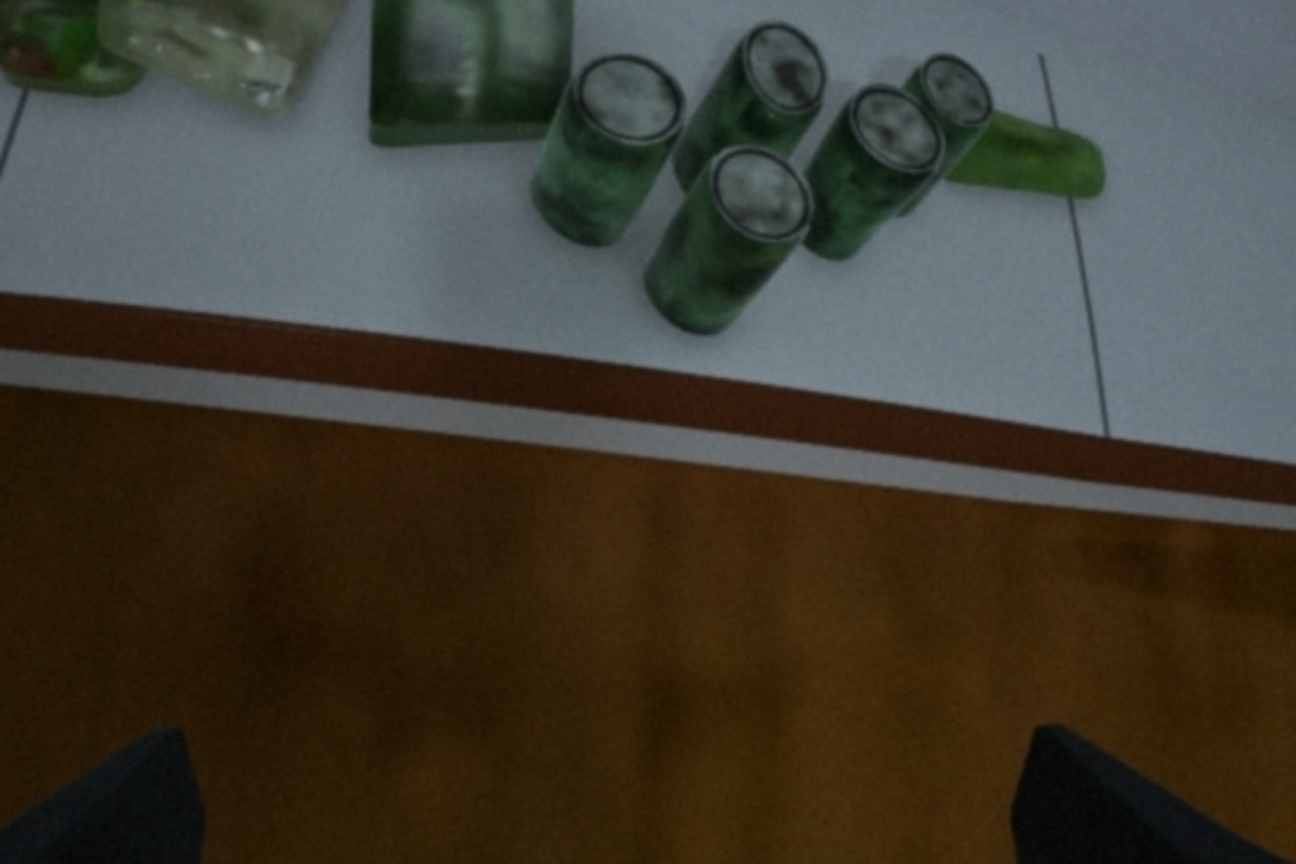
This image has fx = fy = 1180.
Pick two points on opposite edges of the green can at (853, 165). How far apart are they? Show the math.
Real size ≈ 6.1 cm
Edges: (823, 137), (901, 210)
Size in the image = √((901 - 823)² + (210 - 137)²) = 107 px
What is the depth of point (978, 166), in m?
0.749
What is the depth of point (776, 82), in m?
0.607
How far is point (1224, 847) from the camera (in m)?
0.083
